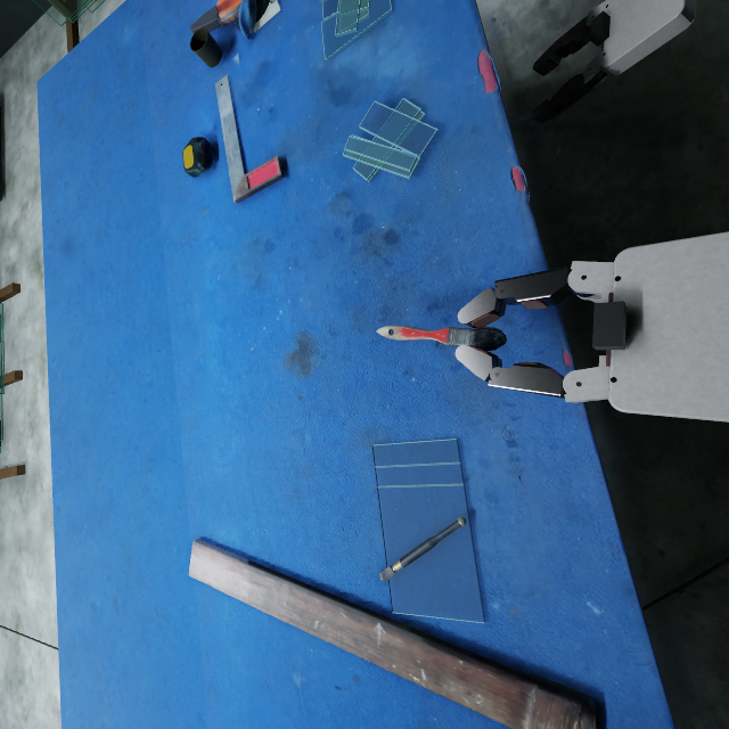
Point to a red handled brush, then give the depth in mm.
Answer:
(485, 341), 436 mm

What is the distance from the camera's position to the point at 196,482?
0.724 metres

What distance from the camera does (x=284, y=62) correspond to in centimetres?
71.7

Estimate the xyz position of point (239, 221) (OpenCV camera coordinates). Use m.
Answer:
(-0.265, -0.303, 0.732)

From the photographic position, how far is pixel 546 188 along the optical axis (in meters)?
1.217

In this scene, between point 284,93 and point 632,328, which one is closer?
point 632,328

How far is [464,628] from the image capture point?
0.505 meters

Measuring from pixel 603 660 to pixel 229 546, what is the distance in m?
0.618

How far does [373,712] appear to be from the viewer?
54.7cm

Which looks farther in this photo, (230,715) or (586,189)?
(586,189)

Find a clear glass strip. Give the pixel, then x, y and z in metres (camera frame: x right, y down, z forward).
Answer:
[452,476], at (0.134, 0.170, 0.522)

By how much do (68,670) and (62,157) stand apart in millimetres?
1375

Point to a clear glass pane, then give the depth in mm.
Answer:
(434,591), 520 mm

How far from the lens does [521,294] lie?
0.385 meters

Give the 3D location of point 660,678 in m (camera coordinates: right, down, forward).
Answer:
(0.358, 0.380, 0.418)

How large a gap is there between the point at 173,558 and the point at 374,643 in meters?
0.464

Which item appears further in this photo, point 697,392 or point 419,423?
point 419,423

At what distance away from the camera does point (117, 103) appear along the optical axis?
0.931 meters

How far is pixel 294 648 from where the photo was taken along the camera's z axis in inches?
23.95

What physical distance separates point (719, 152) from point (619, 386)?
1287 mm
